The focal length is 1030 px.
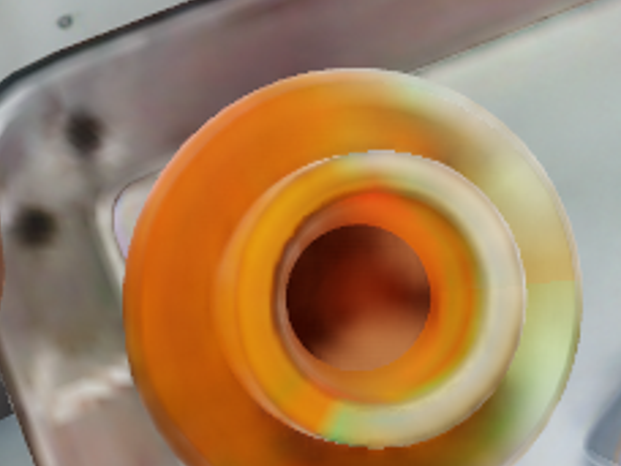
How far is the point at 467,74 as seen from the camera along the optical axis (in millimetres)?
177

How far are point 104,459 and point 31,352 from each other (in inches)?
0.83

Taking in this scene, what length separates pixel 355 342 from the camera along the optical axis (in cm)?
8.6

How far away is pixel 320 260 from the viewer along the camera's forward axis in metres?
0.09

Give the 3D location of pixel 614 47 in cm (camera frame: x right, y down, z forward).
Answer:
(5.2, -3.2, 17.9)

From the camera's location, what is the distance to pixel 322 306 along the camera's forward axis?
86 mm

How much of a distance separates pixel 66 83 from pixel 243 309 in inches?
4.31

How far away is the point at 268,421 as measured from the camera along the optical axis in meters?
0.09

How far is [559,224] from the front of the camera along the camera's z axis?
3.45 inches

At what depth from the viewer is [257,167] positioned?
0.09 meters

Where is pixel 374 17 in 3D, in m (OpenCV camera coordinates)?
(0.011, -0.037, 0.174)

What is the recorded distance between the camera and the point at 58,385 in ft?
0.55
